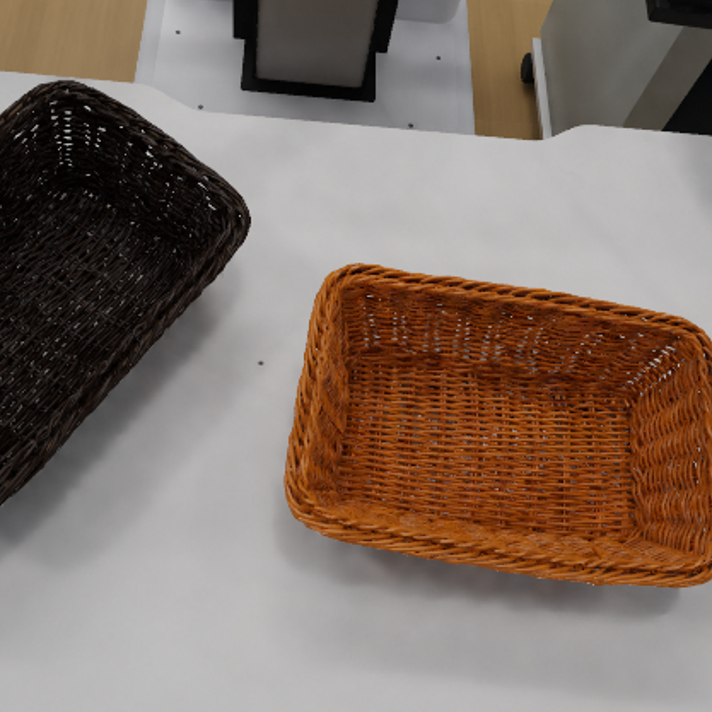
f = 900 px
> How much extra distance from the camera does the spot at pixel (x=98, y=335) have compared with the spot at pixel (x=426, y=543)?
4.0 inches
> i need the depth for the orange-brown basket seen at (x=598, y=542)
25.6 inches
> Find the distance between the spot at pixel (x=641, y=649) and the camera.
25.9 inches
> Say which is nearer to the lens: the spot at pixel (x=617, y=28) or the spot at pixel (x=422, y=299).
the spot at pixel (x=422, y=299)
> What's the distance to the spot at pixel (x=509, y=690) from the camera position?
25.1 inches
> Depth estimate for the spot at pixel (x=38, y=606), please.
24.5 inches
